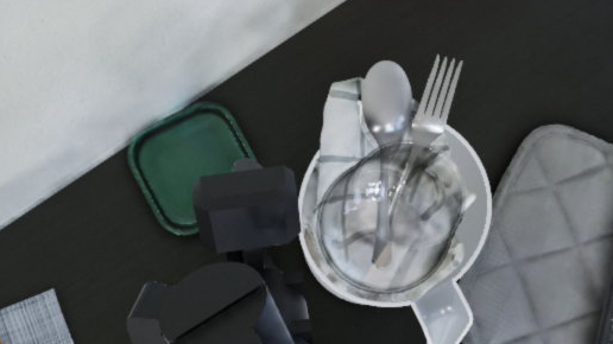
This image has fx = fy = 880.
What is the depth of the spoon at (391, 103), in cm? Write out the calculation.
Physical span ≈ 3.4 cm
Endpoints: (361, 103), (411, 103)
Span in pixels = 411 − 361 = 50 px
Distance from the camera = focal length × physical span ÷ span in pixels = 880 × 3.4 ÷ 50 = 59.8 cm
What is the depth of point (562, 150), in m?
0.71
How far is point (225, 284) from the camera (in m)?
0.45
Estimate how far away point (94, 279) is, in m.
0.67
